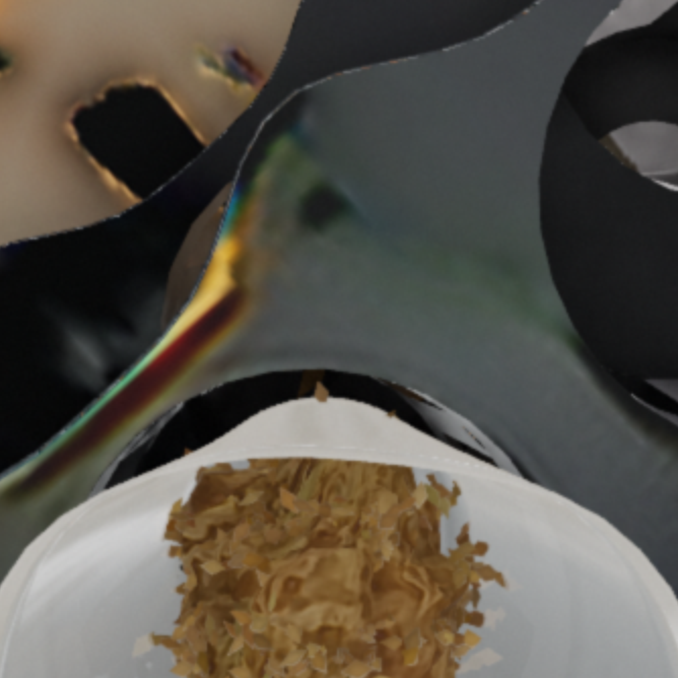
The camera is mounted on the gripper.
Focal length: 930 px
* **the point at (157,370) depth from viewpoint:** 12.6 centimeters
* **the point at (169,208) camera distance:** 16.4 centimeters
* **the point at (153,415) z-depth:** 12.6 centimeters
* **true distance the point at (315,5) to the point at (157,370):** 7.4 centimeters
